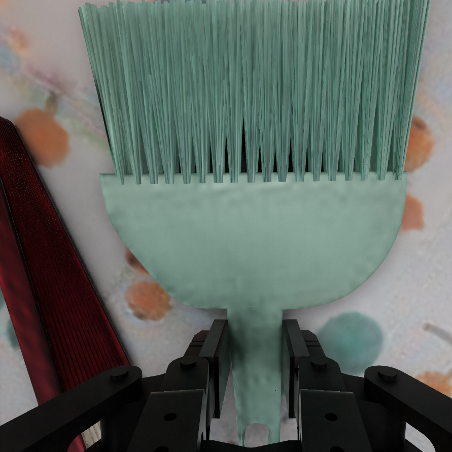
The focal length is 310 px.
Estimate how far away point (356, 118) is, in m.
0.11
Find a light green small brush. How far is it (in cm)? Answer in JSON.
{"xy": [277, 73], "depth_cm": 11.1}
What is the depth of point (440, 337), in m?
0.15
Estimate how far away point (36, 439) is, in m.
0.06
